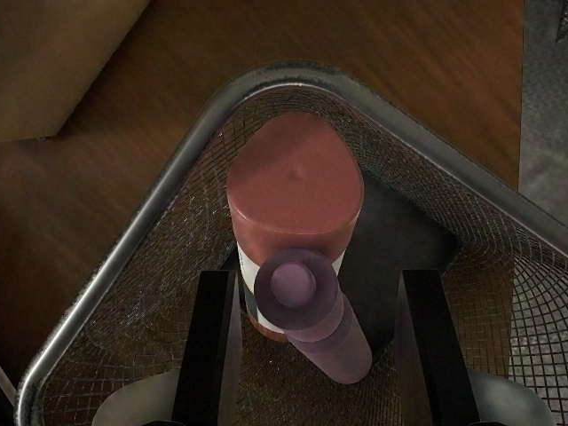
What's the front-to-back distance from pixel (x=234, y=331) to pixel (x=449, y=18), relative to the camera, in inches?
3.8 inches
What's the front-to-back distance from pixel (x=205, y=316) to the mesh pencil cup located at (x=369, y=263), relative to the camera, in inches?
4.6 inches
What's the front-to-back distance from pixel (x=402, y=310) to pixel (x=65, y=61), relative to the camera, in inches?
2.8 inches
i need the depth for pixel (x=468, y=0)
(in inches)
8.7 inches
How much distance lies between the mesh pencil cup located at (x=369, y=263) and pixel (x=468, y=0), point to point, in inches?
3.6 inches
